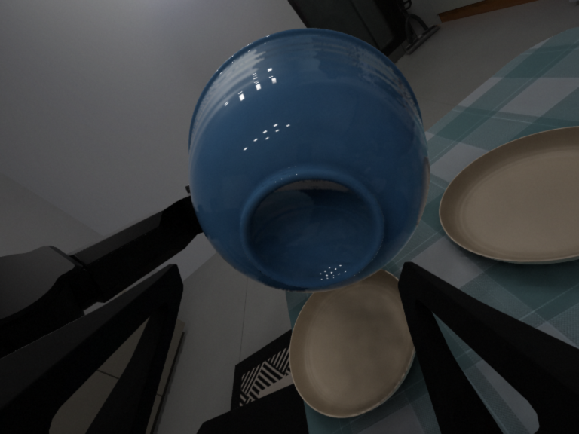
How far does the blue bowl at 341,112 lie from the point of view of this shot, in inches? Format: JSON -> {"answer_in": 4.4}
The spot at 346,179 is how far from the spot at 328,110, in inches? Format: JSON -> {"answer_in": 1.2}
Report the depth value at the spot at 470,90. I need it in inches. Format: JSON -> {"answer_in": 53.4}
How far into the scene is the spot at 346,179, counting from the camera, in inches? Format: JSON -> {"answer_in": 4.3}
